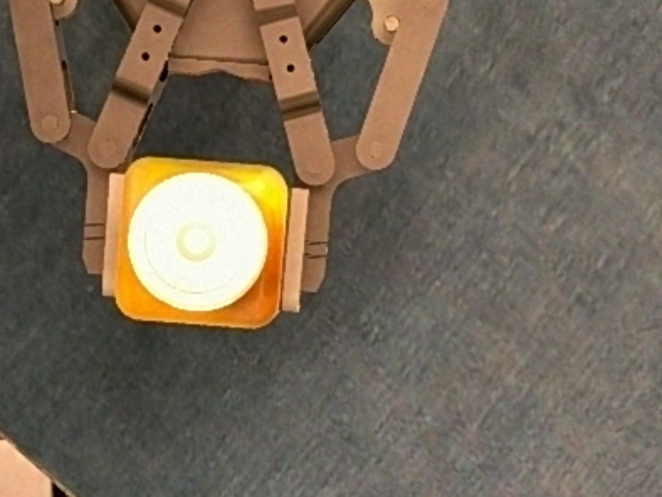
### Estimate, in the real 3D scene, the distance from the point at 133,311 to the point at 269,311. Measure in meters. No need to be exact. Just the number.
0.04

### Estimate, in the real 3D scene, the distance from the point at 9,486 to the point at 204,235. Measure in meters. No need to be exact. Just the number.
0.72

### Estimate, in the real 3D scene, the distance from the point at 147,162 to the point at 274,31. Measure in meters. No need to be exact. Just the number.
0.06

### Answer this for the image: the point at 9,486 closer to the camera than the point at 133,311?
nope

